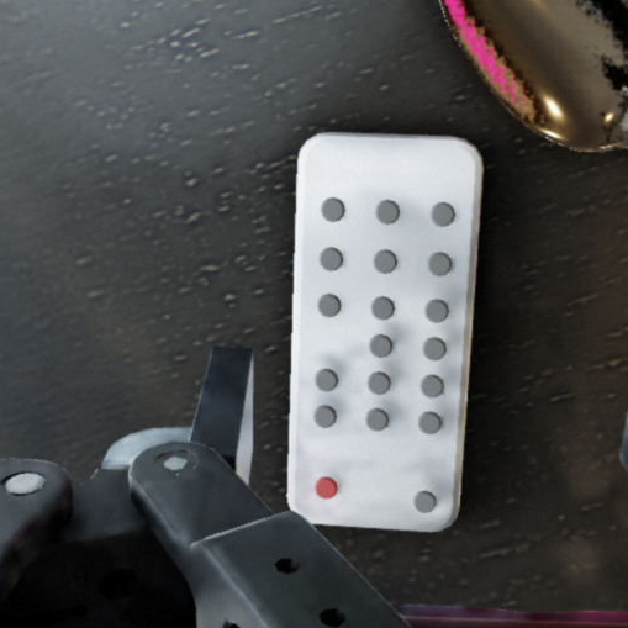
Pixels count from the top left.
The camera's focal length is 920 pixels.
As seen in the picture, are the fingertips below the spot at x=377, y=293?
yes
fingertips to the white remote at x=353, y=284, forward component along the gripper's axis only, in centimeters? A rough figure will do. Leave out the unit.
5
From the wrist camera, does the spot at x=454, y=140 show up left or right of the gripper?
right
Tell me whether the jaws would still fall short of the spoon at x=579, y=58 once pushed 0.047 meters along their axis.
yes
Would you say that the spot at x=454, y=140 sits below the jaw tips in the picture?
no
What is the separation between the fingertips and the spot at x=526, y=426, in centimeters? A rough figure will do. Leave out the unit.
7
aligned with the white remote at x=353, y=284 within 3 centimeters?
yes
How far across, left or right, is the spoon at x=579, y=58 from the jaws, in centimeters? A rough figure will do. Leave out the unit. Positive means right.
4
